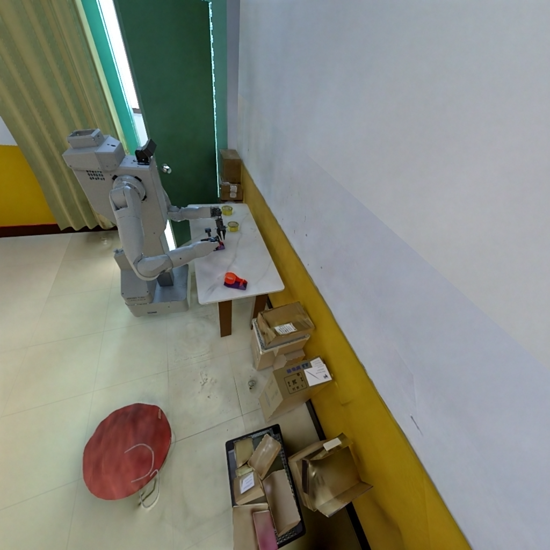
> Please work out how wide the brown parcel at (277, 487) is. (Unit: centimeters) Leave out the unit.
13.5
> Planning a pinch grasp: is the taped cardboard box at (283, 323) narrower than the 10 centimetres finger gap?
No.
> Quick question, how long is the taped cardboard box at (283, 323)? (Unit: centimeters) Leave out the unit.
34.6
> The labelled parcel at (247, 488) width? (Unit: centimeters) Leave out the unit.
14.6
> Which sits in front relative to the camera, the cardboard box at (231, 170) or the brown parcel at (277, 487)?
brown parcel
